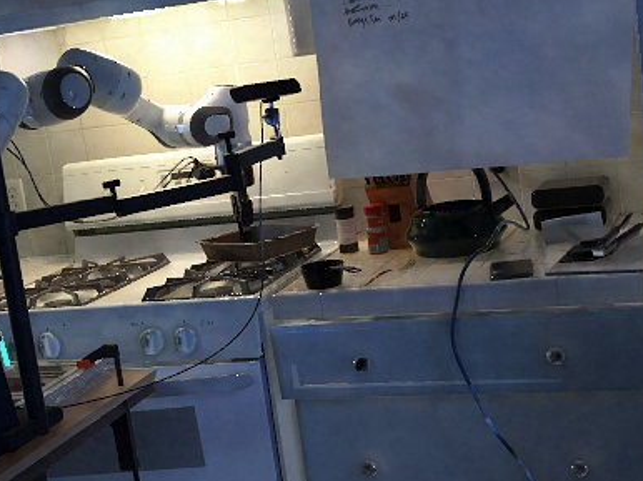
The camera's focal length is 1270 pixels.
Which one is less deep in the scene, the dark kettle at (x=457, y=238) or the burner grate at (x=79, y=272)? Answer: The dark kettle sits closer.
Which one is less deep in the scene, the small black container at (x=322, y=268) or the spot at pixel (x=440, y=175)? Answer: The small black container at (x=322, y=268) sits closer.
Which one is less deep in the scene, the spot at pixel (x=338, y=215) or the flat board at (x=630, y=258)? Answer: The flat board at (x=630, y=258) sits closer.
